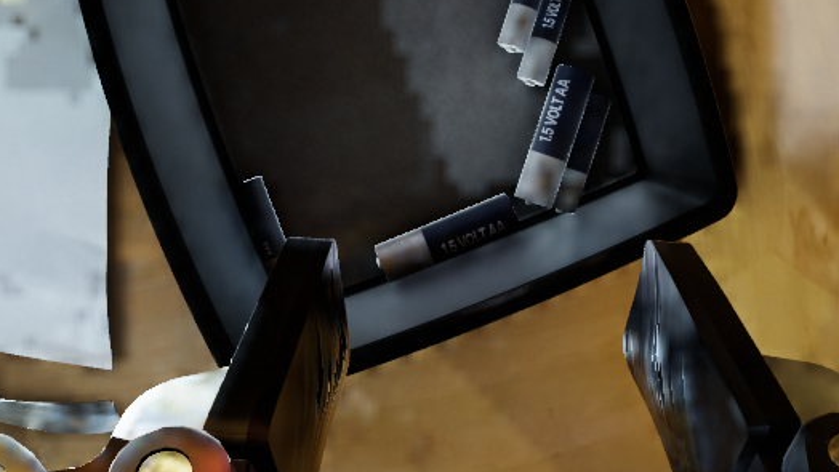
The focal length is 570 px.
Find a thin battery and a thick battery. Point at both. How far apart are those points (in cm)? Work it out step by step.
Thin battery: pixel (256, 218), depth ≈ 18.6 cm
Thick battery: pixel (567, 108), depth ≈ 19.3 cm
Gap in the image plane ≈ 11.2 cm
Depth gap = 19.3 − 18.6 = 0.7 cm
Straight-line distance = √(gap in the image plane² + depth gap²) = √(11.2² + 0.7²) = 11.2 cm
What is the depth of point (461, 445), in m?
0.213
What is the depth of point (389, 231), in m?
0.203
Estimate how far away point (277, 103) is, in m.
0.193
